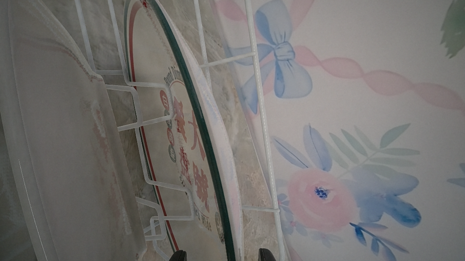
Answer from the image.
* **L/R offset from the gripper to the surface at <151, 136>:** left: 3 in
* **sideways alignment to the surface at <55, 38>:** left: 2 in
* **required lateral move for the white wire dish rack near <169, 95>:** left
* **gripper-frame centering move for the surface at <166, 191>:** left: 2 in, down: 2 in
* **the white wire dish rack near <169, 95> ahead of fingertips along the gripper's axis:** 4 in
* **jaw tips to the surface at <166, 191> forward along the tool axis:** 4 in
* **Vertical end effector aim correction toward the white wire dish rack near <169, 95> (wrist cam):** up
